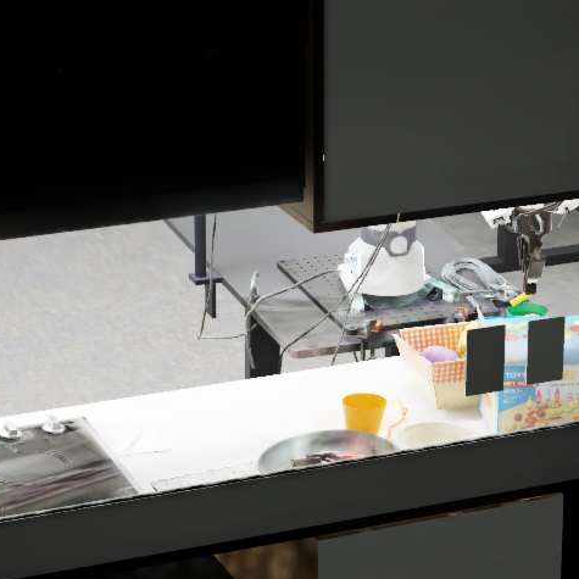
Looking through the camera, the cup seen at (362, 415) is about fourteen feet away.
